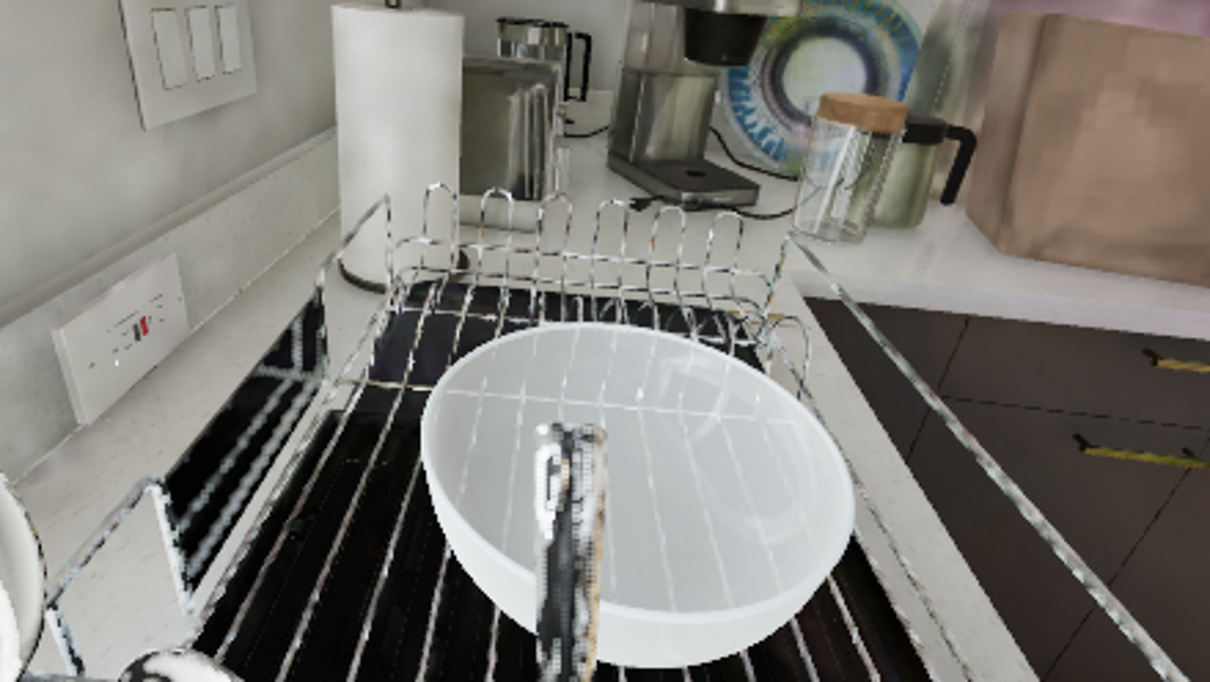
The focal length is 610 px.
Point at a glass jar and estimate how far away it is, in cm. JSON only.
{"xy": [853, 160], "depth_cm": 84.6}
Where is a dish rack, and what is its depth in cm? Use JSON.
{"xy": [402, 642], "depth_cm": 26.5}
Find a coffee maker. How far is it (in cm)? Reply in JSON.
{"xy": [642, 147], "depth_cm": 109.6}
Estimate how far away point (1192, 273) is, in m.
0.864
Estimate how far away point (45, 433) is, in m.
0.423
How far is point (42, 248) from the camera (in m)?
0.428
